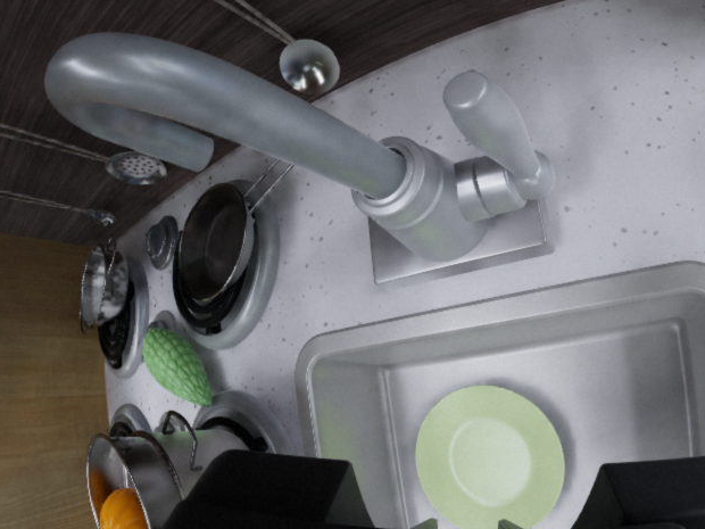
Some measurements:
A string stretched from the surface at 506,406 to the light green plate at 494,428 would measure 2 centimetres.
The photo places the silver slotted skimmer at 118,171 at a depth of 32 centimetres.
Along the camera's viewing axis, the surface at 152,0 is 19 centimetres out.
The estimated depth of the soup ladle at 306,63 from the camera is 23 centimetres.
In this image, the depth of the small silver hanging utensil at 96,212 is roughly 38 centimetres.
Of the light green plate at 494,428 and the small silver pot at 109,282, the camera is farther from the small silver pot.
